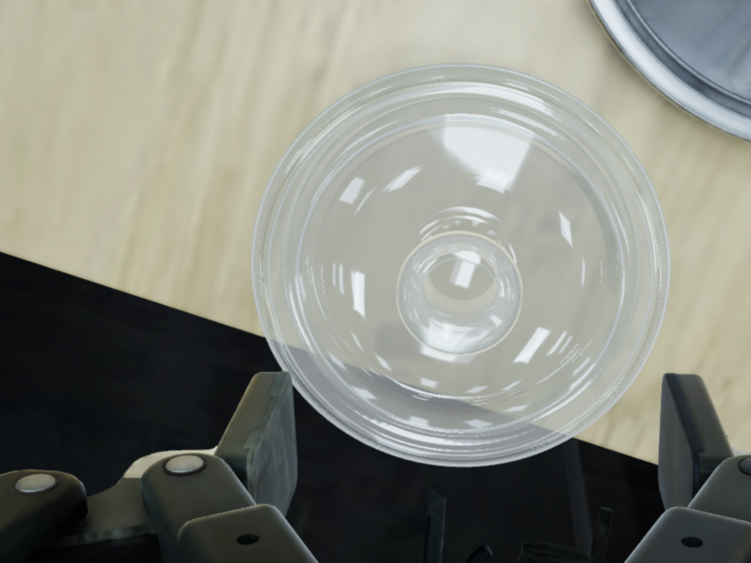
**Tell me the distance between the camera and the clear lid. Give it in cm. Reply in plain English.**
Maybe 23.4 cm.

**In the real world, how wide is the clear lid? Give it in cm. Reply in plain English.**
I'd estimate 8.8 cm.

